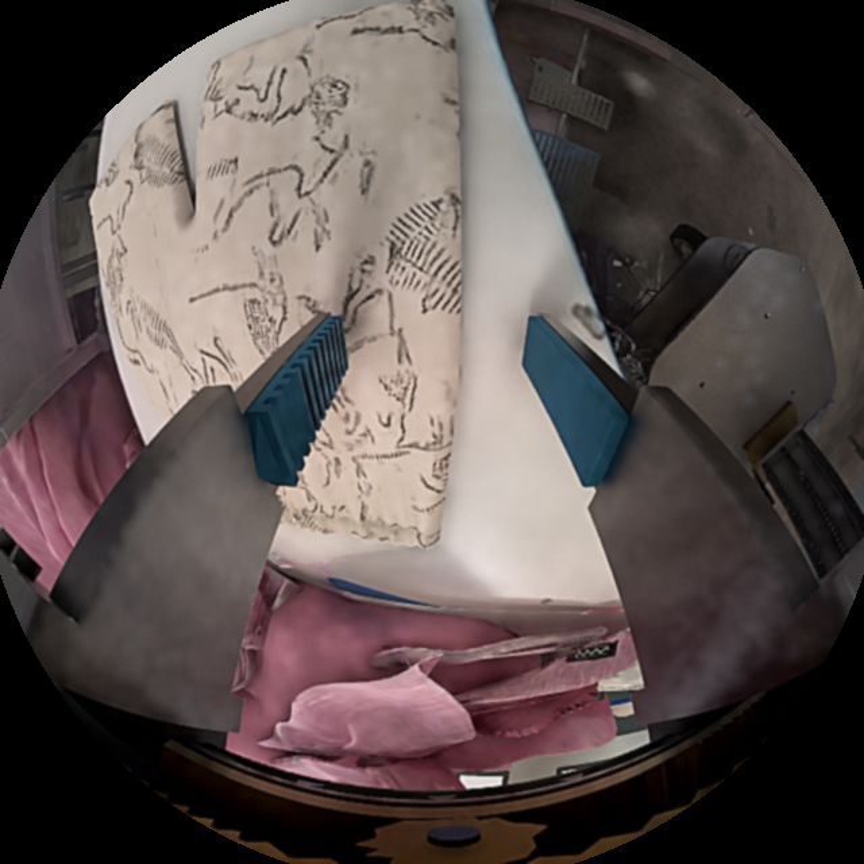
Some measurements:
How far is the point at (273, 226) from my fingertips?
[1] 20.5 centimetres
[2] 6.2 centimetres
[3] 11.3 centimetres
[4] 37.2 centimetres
2
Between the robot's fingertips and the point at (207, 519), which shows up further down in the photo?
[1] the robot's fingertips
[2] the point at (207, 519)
2
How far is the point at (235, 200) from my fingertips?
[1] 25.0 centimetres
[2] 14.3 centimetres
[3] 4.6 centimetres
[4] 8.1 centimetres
4
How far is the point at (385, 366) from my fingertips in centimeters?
2.1 centimetres
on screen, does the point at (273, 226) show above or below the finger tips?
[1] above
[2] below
1
